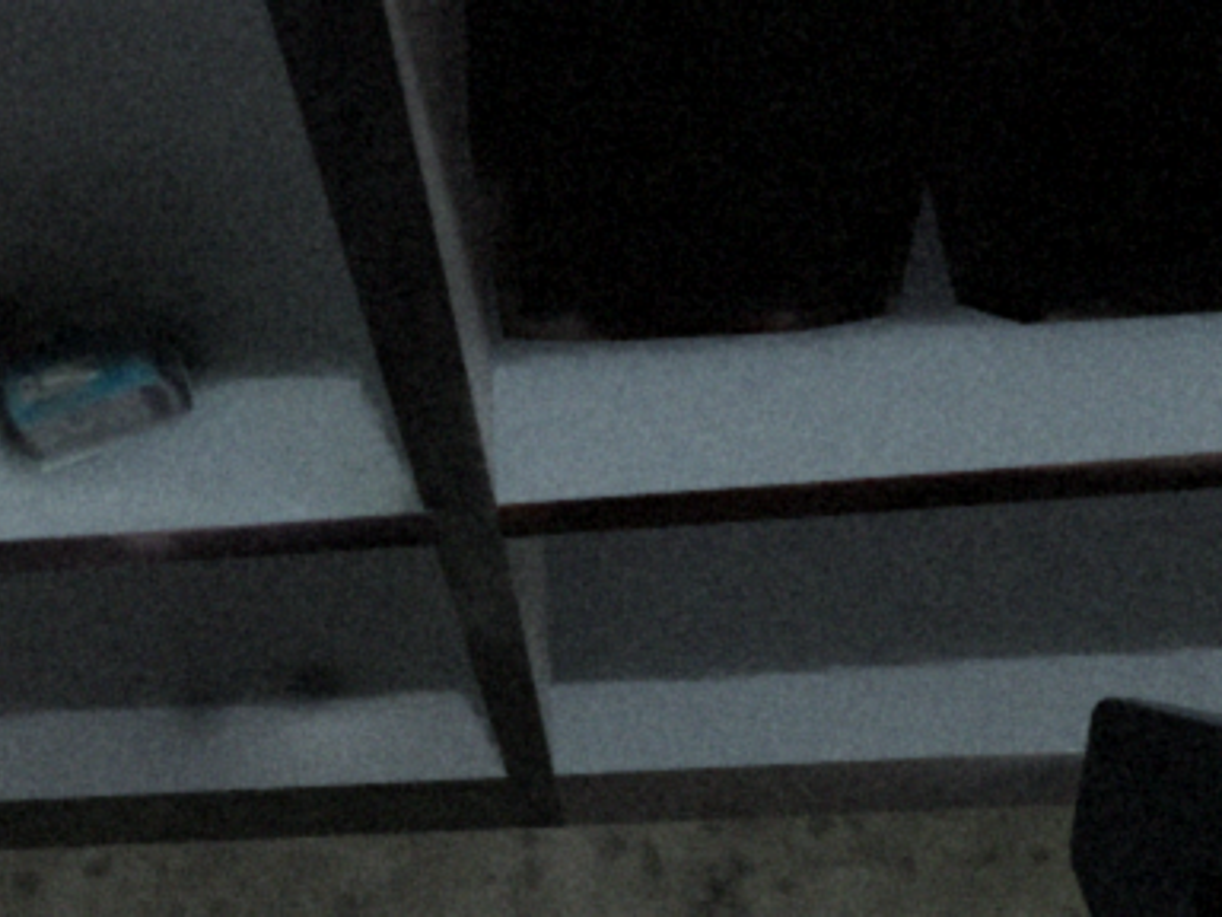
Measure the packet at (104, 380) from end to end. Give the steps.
True size ≈ 6.9 cm
Opposite edges: (6, 420), (178, 351)
Size in pixels = √((178 - 6)² + (420 - 351)²) = 185 px
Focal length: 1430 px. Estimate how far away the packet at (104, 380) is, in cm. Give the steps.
Depth = focal length × true size / size in pixels = 1430 × 6.9 / 185 = 53.3 cm
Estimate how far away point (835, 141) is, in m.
0.440
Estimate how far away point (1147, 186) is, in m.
0.448
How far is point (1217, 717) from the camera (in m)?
0.092
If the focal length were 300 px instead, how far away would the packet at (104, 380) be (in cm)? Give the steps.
Depth = focal length × true size / size in pixels = 300 × 6.9 / 185 = 11.2 cm
